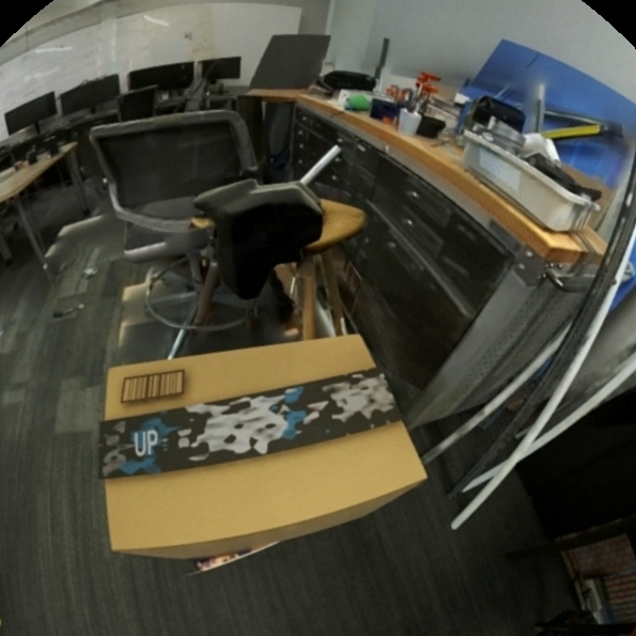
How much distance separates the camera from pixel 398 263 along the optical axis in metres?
0.900

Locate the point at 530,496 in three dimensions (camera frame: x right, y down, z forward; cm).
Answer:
(97.9, 77.8, 95.8)

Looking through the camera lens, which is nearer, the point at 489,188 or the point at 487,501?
the point at 489,188

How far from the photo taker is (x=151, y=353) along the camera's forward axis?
1259 millimetres

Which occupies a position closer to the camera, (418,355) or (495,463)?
(418,355)

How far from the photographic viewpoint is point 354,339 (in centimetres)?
38.8

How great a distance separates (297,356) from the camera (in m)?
0.359

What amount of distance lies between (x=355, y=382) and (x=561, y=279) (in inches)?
22.70

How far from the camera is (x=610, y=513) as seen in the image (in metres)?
0.538

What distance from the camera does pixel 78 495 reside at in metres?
0.748

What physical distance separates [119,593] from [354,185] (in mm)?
1725

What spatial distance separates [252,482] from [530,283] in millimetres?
559

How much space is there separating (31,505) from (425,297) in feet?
5.438

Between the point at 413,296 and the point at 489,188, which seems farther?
the point at 413,296

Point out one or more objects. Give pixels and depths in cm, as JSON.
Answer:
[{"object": "taped cardboard box", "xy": [305, 444], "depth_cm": 27.8}]

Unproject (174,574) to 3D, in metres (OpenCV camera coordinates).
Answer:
(-0.478, 0.823, 0.651)

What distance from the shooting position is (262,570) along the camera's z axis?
2.365ft

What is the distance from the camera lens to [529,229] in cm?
44.3
